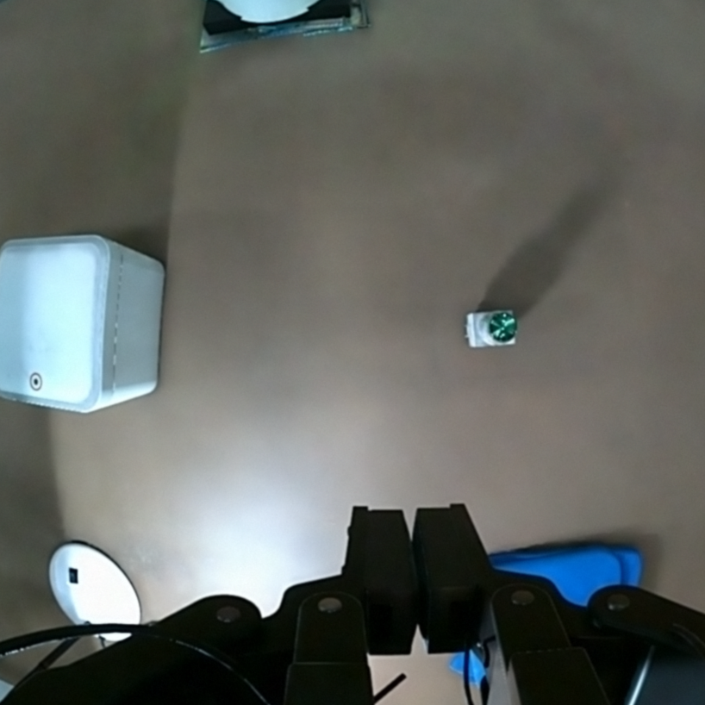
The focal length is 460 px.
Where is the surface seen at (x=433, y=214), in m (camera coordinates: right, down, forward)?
(0.079, -0.136, 0.432)

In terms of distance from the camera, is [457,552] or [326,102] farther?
[326,102]

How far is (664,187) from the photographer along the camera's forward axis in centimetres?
41.0

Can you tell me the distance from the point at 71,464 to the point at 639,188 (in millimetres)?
727

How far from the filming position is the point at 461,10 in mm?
422

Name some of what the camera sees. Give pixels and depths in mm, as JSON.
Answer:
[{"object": "white desk lamp", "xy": [92, 570], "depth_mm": 449}, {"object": "white box", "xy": [94, 354], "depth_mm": 339}]

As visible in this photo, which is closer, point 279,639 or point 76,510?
point 279,639

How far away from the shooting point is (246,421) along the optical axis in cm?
45.2

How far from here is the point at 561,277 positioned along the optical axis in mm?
424

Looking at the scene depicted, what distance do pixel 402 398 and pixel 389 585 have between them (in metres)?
0.352

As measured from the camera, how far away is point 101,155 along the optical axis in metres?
0.458

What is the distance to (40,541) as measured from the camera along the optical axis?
480mm

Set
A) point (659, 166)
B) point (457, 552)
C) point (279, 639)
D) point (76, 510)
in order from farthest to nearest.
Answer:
1. point (76, 510)
2. point (659, 166)
3. point (457, 552)
4. point (279, 639)

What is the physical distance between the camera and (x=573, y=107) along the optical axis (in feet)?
1.365

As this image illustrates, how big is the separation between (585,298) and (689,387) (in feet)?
0.548

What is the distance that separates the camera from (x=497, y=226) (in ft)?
1.403

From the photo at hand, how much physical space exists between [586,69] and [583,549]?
1.774ft

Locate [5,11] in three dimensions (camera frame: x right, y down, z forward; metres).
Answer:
(-0.605, -0.578, 0.471)
